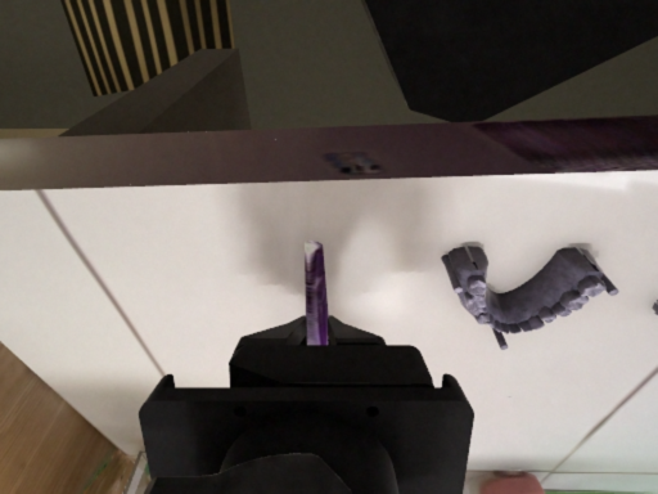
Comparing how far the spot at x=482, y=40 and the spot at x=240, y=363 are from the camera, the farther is the spot at x=482, y=40.
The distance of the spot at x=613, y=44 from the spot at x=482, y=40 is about fifteen centimetres.
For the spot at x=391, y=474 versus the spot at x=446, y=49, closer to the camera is the spot at x=391, y=474.
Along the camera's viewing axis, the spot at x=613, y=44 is forty centimetres out.
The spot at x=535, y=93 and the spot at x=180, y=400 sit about fifty-one centimetres from each other.
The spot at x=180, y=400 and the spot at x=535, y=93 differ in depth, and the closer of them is the spot at x=180, y=400.
